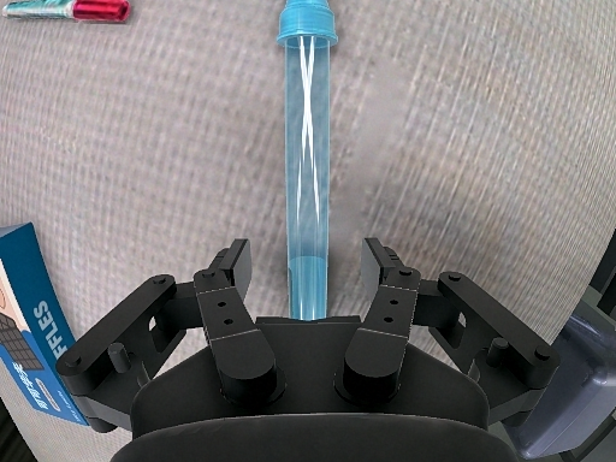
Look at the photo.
Query: I need to know: is the toy at (302, 154) nearer the camera than the spot at pixel (45, 195) is?
Result: Yes.
Query: What's the as-the-crow-flies distance from the spot at pixel (255, 23) to the toy at (302, 154)? Report lengths in centimeters.
Result: Around 9.1cm.
Query: Find which of the spot at pixel (120, 246) and the spot at pixel (255, 23) lies farther from the camera.
Result: The spot at pixel (120, 246).
Query: How far is the spot at pixel (398, 149) from where the picture was taken? Report lengths in centimeters.
Result: Around 18.7cm.
Query: I'm trying to figure out if the spot at pixel (33, 128) or the spot at pixel (317, 1) is closer to the camera. Which?
Result: The spot at pixel (317, 1).
Query: Give me the depth of the spot at pixel (236, 70). Report lengths in centimeters.
Result: Around 16.9cm.
